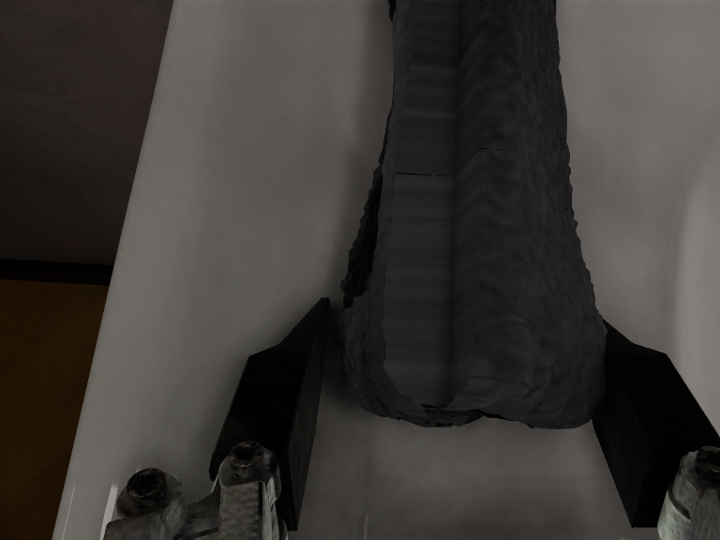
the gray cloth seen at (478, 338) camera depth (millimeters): 106
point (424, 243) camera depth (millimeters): 125
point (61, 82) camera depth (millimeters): 498
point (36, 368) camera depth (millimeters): 966
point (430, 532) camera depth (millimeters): 148
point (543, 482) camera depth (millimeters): 150
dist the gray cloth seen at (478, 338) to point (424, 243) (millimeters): 27
